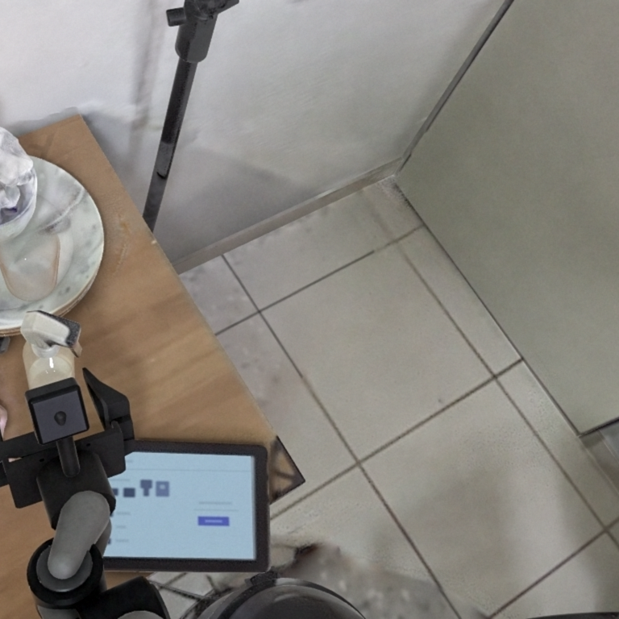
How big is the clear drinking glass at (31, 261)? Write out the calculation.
True size ~ 9.7 cm
Opposite edges: (17, 218), (44, 298)
Size in pixels = sqrt((44 - 17)**2 + (298 - 218)**2) = 84 px
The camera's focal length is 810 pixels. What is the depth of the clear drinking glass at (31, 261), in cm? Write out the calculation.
Distance from the camera = focal length * true size / size in pixels = 810 * 9.7 / 84 = 93.5 cm
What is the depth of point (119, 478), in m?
0.859
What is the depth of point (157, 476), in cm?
86.6
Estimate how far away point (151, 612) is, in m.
0.578
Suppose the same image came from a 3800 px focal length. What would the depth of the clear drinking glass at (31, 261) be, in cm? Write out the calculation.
Distance from the camera = focal length * true size / size in pixels = 3800 * 9.7 / 84 = 438.8 cm
